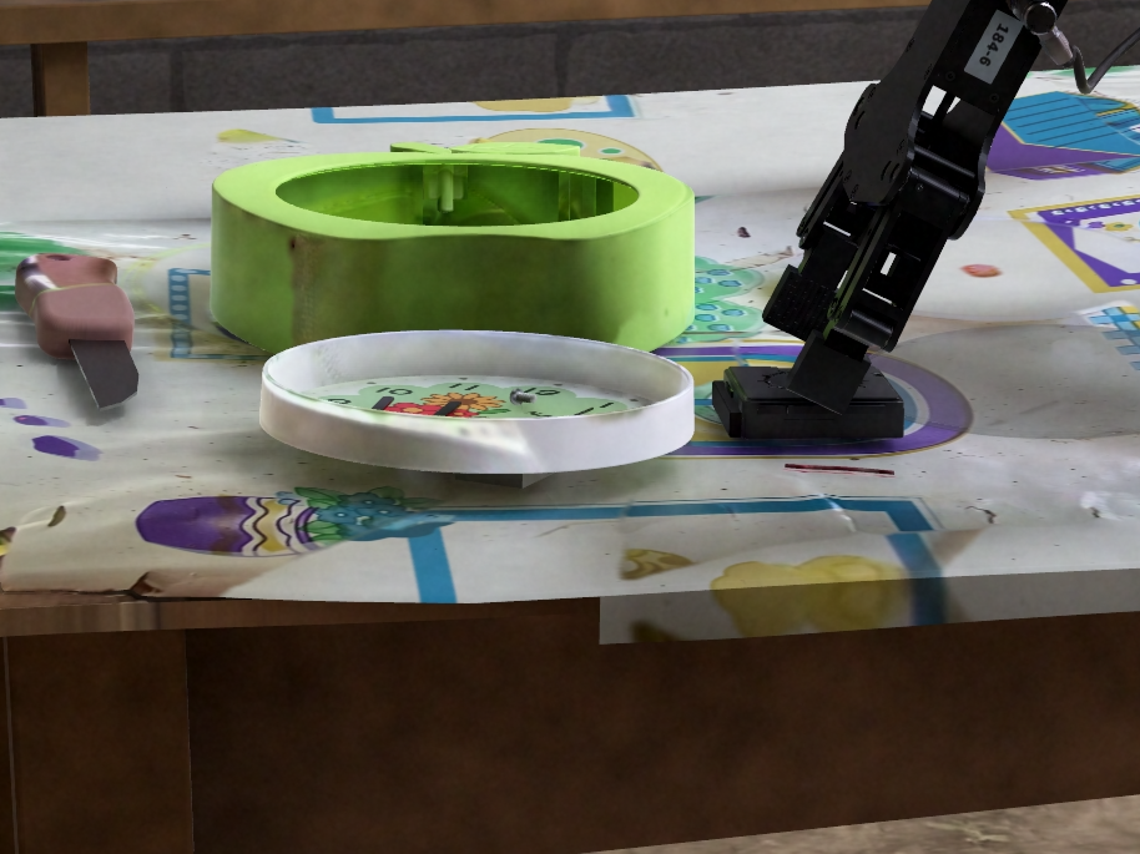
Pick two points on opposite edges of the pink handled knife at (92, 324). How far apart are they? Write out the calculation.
Physical span ≈ 3.2 cm
Edges: (38, 345), (132, 309)
Apparent span = √((132 − 38)² + (345 − 309)²) = 101 px
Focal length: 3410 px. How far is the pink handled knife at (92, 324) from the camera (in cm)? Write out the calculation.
Distance = focal length × physical span ÷ apparent span = 3410 × 3.2 ÷ 101 = 108.0 cm
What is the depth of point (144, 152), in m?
1.34
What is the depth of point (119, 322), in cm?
104.2
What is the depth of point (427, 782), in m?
0.90
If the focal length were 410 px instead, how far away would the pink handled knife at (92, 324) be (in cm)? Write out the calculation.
Distance = focal length × physical span ÷ apparent span = 410 × 3.2 ÷ 101 = 13.0 cm
